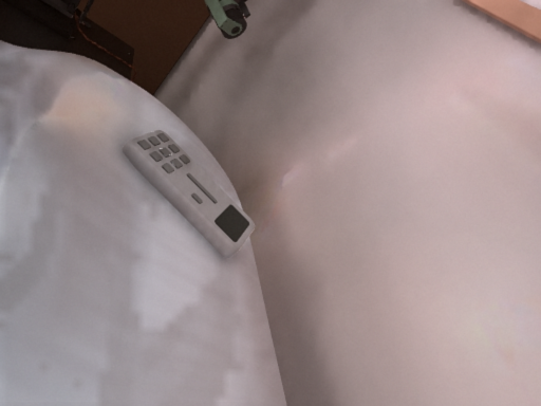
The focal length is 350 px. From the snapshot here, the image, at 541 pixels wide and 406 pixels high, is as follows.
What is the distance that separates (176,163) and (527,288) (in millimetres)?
382

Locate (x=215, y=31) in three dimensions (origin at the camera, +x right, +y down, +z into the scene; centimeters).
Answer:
(-22.4, -69.2, 141.3)

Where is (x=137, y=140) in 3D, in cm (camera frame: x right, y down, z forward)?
(-12.9, -6.1, 34.1)

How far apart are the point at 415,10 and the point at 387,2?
87mm

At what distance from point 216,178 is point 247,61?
2.438ft

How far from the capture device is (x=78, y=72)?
1.106 ft

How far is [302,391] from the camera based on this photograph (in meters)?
0.508

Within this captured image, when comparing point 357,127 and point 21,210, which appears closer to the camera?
point 21,210

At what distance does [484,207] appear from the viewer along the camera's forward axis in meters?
0.419

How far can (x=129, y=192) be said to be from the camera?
0.311 m

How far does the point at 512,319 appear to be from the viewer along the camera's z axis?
1.178 feet

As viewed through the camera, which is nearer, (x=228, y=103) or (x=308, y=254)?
(x=308, y=254)

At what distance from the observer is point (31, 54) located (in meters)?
0.297

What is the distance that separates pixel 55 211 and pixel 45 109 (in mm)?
96

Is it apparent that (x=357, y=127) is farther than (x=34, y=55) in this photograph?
Yes

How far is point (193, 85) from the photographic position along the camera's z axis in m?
1.360

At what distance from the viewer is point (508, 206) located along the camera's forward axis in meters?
0.400

